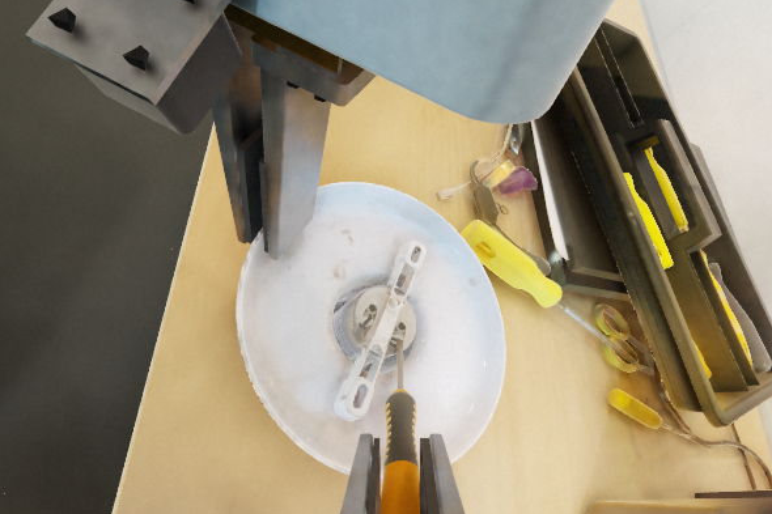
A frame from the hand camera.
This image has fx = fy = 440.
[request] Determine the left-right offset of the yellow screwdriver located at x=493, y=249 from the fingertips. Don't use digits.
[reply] Right by sixty-seven millimetres
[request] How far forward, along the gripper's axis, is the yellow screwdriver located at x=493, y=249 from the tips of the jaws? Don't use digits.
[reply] One hundred eighty millimetres
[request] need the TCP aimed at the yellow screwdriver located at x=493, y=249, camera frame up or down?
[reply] Up
